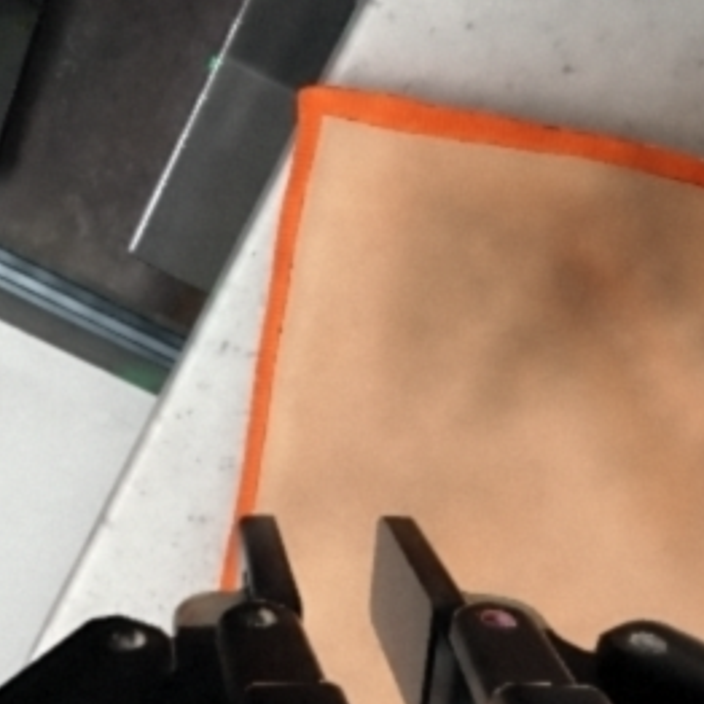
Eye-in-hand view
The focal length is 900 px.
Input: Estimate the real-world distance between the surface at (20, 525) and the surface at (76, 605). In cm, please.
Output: 17.9 cm
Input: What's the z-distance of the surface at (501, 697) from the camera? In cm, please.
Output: 10.6 cm
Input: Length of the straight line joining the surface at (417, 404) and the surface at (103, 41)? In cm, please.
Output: 90.8 cm
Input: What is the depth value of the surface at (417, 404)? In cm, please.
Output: 23.4 cm
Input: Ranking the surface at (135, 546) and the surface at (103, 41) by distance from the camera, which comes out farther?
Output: the surface at (103, 41)
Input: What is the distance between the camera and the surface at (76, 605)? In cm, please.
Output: 23.9 cm
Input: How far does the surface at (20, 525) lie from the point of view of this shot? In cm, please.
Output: 39.9 cm
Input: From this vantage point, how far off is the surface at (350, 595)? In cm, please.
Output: 24.1 cm
